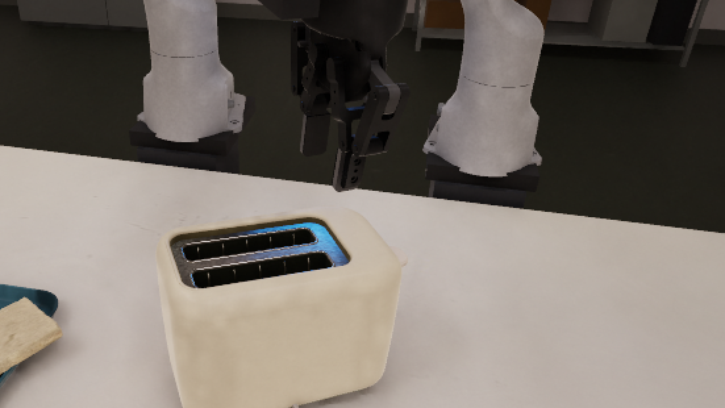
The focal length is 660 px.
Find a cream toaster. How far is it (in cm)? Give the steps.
Location: (263, 292)
Endpoints: (164, 331), (398, 297)
Size in the image = √((398 - 164)² + (331 - 297)²) = 236 px
Actual size ≈ 21.5 cm
Distance from the camera = focal length · actual size / size in the image = 660 · 21.5 / 236 = 60.1 cm
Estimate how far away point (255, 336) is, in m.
0.573
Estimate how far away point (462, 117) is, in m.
1.009
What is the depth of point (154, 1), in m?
0.998
